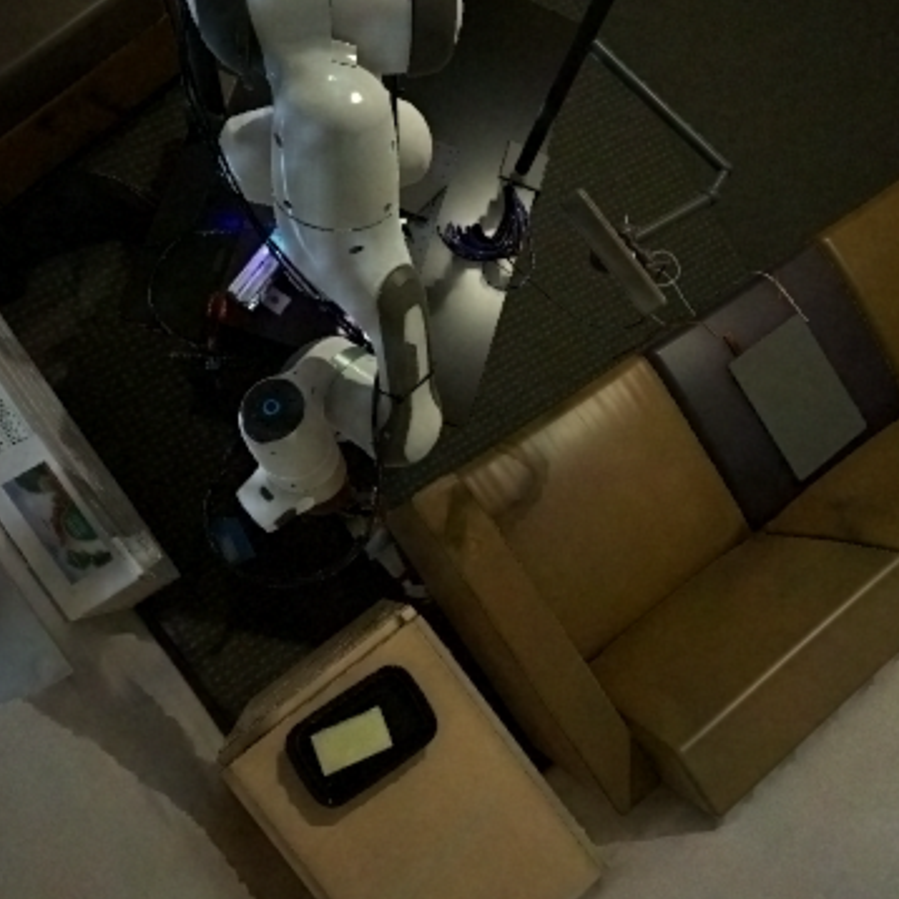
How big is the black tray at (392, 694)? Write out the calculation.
Real span ≈ 22.6 cm
Opposite edges: (298, 777), (424, 694)
Apparent span = √((424 - 298)² + (777 - 694)²) = 151 px
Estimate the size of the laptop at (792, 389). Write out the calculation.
Real span ≈ 33.7 cm
Opposite edges: (762, 339), (832, 456)
Apparent span = √((832 - 762)² + (456 - 339)²) = 136 px
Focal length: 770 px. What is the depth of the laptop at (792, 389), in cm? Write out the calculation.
Distance from the camera = focal length × real span / apparent span = 770 × 33.7 / 136 = 190.8 cm
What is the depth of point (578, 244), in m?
2.301
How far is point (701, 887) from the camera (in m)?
1.188
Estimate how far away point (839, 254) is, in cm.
198.0
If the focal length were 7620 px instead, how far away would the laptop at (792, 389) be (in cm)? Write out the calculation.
Distance from the camera = focal length × real span / apparent span = 7620 × 33.7 / 136 = 1888.2 cm
